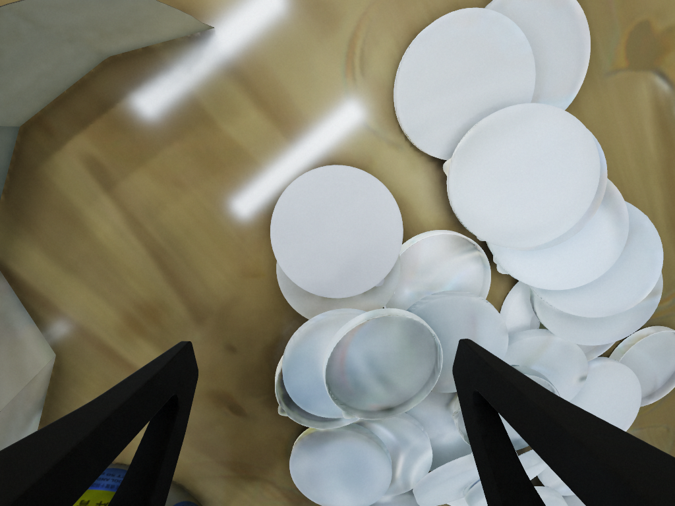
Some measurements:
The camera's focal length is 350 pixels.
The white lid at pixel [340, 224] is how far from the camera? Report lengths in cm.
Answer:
~14.4 cm
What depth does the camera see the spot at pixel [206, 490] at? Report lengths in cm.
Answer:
~19.3 cm
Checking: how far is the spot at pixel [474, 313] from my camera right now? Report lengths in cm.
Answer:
~16.3 cm
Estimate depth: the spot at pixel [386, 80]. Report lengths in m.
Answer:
~0.142 m
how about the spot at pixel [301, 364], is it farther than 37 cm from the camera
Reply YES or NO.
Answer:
NO
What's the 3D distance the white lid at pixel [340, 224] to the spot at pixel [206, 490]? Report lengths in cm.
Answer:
~16.6 cm
